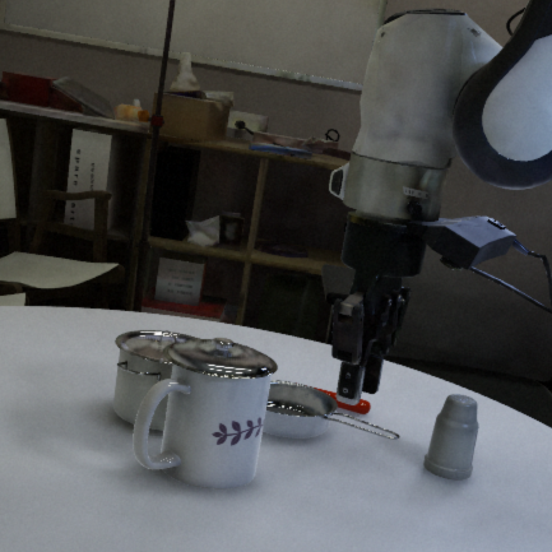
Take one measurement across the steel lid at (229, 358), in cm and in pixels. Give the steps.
Actual size: about 8.9 cm
Edge pixels: (167, 358), (271, 358)
Size in pixels = 271 - 167 = 104 px
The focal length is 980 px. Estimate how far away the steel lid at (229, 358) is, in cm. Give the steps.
Distance from the camera = focal length * actual size / size in pixels = 980 * 8.9 / 104 = 83.9 cm
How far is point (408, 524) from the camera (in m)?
0.790
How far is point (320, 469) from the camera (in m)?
0.869
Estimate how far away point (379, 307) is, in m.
0.882
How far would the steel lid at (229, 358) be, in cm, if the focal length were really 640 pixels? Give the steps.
Distance from the camera = focal length * actual size / size in pixels = 640 * 8.9 / 104 = 54.8 cm
